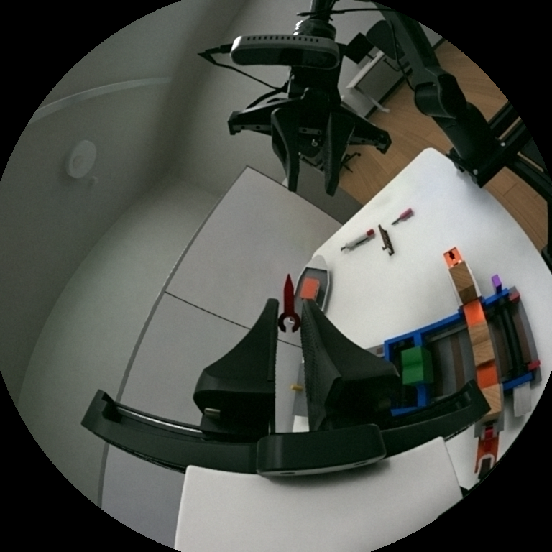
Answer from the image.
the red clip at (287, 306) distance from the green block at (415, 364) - 8 in
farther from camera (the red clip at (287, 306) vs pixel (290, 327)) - pixel (290, 327)
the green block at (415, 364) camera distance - 7 in
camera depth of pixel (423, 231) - 13 in
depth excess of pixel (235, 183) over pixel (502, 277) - 27 in
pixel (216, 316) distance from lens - 20 in
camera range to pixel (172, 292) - 19 in
